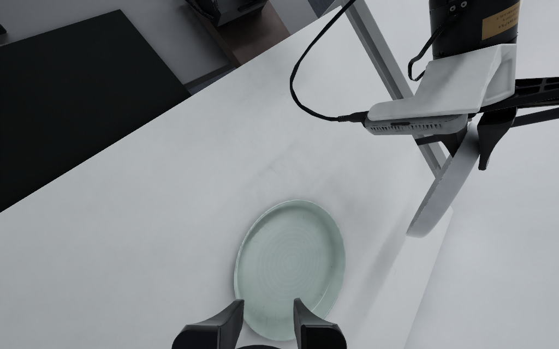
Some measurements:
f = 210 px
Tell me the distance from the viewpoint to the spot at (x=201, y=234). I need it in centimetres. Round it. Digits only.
25
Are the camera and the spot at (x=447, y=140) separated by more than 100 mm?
yes
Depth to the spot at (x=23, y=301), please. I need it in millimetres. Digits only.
177
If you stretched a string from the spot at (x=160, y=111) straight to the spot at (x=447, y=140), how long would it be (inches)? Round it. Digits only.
14
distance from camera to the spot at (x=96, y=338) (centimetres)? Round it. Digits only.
20
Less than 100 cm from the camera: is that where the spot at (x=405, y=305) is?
yes
